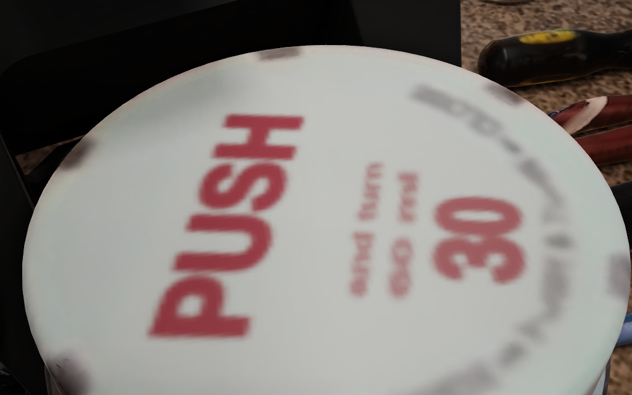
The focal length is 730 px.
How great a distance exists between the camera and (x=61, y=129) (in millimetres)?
159

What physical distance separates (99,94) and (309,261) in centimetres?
6.3

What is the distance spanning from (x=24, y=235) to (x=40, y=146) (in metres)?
0.073

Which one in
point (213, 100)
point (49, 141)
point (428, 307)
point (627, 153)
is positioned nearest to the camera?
point (428, 307)

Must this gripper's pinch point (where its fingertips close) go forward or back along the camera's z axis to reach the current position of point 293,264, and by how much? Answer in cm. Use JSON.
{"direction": "back", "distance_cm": 2.2}

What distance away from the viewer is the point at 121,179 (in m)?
0.072

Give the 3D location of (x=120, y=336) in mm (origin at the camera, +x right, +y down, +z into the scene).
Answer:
(-16, 11, 59)

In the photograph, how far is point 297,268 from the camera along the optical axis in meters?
0.064

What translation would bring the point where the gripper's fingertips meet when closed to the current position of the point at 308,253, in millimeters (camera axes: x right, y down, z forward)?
(-2, -3, -22)

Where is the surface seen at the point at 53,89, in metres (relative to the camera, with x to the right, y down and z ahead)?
(-0.038, -0.016, 0.107)

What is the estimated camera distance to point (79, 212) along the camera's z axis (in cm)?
6.9

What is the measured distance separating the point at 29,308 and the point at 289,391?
0.024m

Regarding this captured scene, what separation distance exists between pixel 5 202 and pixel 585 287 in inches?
2.78

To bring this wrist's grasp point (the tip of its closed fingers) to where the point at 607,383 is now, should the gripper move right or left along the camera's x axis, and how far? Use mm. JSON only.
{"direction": "right", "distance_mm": 27}

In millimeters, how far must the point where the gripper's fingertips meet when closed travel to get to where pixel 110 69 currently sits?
47

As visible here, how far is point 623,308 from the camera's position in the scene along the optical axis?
2.38 inches

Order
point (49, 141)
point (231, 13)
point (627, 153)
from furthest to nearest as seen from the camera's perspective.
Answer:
point (627, 153) → point (49, 141) → point (231, 13)

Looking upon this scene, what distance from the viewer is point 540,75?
405 mm

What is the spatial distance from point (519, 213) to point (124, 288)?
0.036m

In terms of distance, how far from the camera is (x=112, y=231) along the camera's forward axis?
0.221ft

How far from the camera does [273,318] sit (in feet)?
0.197

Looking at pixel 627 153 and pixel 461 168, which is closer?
pixel 461 168

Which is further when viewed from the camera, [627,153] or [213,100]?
[627,153]

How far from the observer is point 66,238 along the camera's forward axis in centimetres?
6.7

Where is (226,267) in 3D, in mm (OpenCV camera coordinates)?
(-8, 6, 64)

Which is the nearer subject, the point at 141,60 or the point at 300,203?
the point at 300,203
